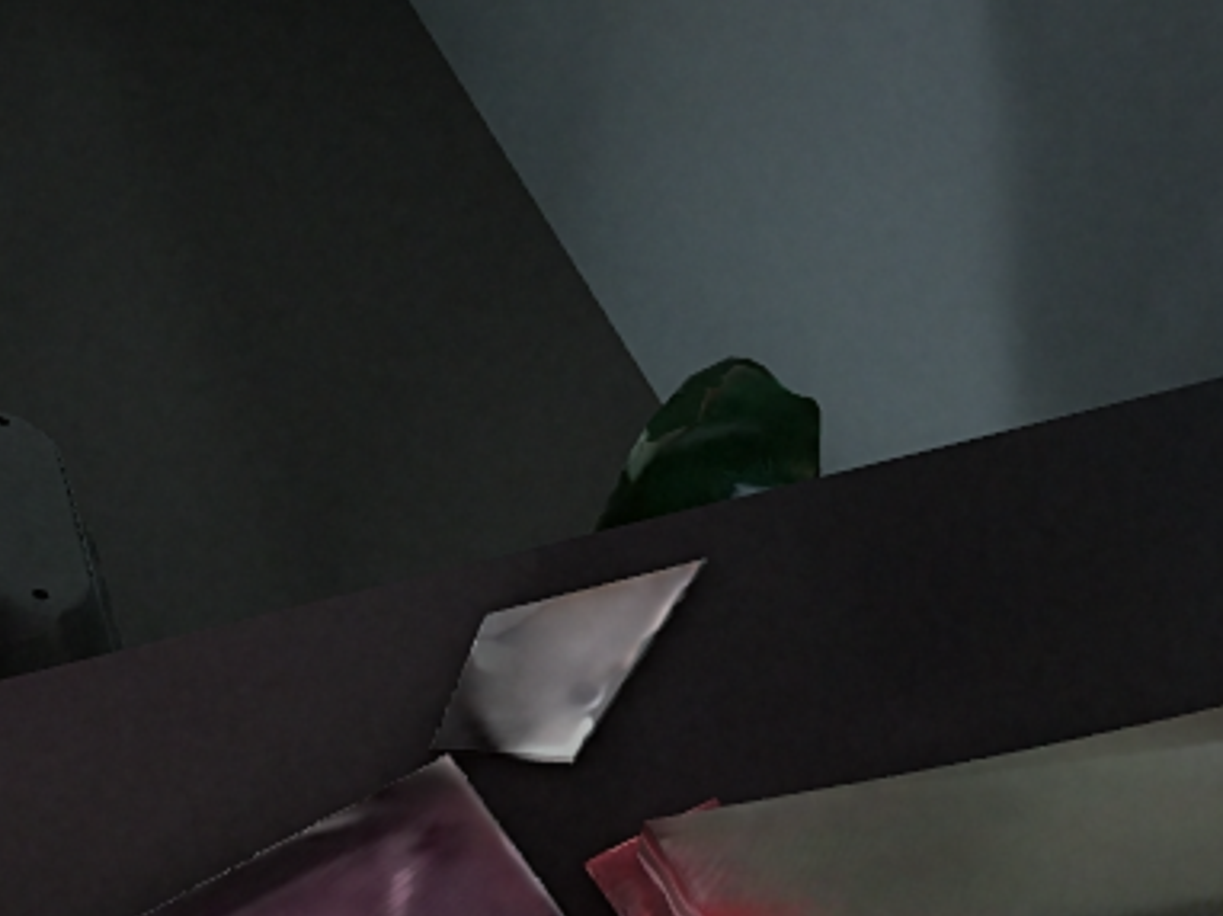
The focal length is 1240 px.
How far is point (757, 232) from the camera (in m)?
1.334
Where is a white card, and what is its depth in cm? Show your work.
Location: (542, 706)
Edge pixels: (501, 612), (620, 691)
Apparent size = sqrt((620 - 501)^2 + (691 - 612)^2) = 143 px
Physical size: about 5.4 cm
Distance = focal length * physical size / apparent size = 1240 * 5.4 / 143 = 46.8 cm
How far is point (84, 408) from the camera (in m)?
1.445
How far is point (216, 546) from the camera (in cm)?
135.3
